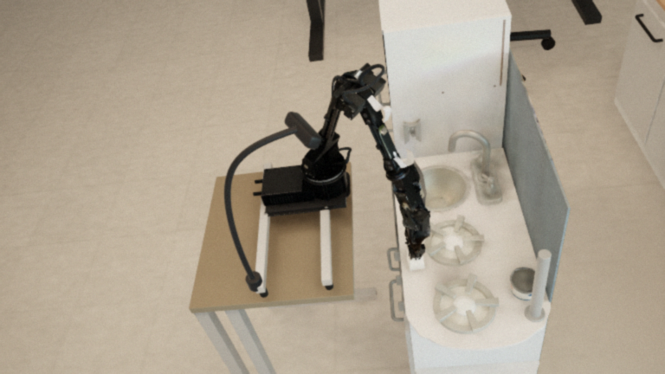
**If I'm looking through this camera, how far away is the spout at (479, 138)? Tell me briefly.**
The spout at (479, 138) lies at roughly 1.35 m from the camera.

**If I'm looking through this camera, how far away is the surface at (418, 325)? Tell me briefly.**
The surface at (418, 325) lies at roughly 1.21 m from the camera.

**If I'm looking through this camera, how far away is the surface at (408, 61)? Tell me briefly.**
The surface at (408, 61) lies at roughly 1.34 m from the camera.

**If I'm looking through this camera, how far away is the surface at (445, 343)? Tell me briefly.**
The surface at (445, 343) lies at roughly 1.17 m from the camera.

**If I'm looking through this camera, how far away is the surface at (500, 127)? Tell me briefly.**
The surface at (500, 127) lies at roughly 1.48 m from the camera.

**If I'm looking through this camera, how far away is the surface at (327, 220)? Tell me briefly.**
The surface at (327, 220) lies at roughly 1.27 m from the camera.

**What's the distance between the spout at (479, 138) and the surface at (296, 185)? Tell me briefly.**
As the crow flies, the spout at (479, 138) to the surface at (296, 185) is 0.44 m.

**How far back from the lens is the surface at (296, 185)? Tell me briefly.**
Relative to the camera, the surface at (296, 185) sits at a depth of 1.31 m.

